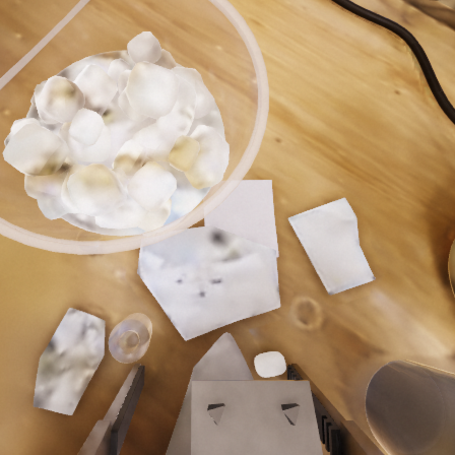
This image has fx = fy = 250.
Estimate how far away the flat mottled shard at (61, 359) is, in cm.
15.9
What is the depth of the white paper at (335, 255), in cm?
18.1
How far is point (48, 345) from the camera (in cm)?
15.7
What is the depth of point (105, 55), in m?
0.10
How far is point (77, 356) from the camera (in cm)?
15.5
